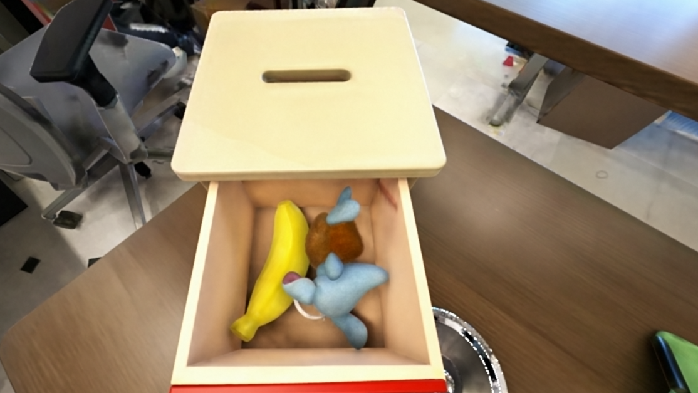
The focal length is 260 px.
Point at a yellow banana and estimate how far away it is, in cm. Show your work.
Position in the image: (263, 296)
Edge pixels: (257, 328), (302, 213)
Size in pixels = √((302 − 257)² + (328 − 213)²) = 123 px
True size ≈ 8.3 cm
Depth = focal length × true size / size in pixels = 260 × 8.3 / 123 = 17.5 cm
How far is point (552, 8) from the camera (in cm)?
16.8
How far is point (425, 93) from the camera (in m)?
0.157
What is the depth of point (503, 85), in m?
1.328
